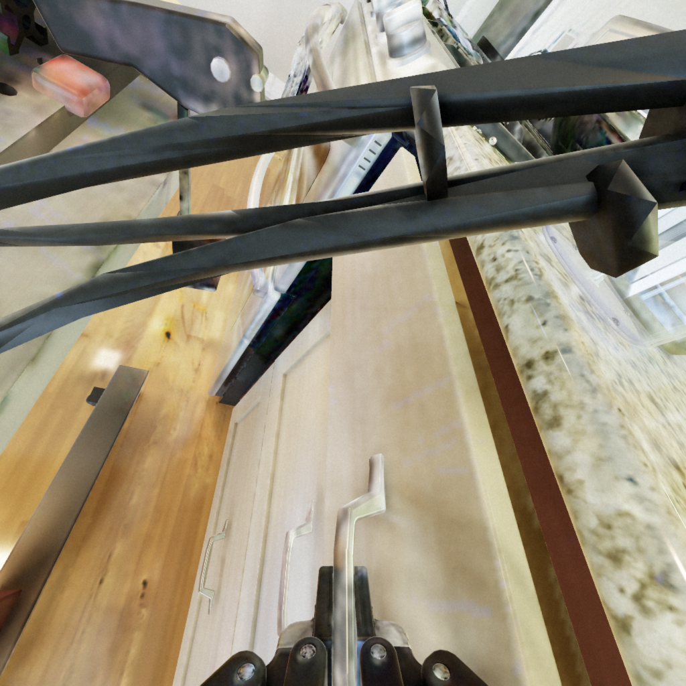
Q1. Can you tell how far the drawer at column 203, row 619 is from the camera? I need it in inches. Digits only.
A1. 20.7

Q2. Can you tell how far the spot at column 507, row 447 is from the camera? I need it in inches. Digits only.
A2. 12.2

Q3. Can you tell how far the spot at column 368, row 595 is from the camera? I need it in inches. Digits only.
A3. 4.8

Q4. Can you tell how far the spot at column 13, row 141 is from the camera? I need it in inches. Digits only.
A4. 3.5

Q5. Can you tell how far the spot at column 245, row 295 is from the camera? I need it in inches. Digits only.
A5. 31.3

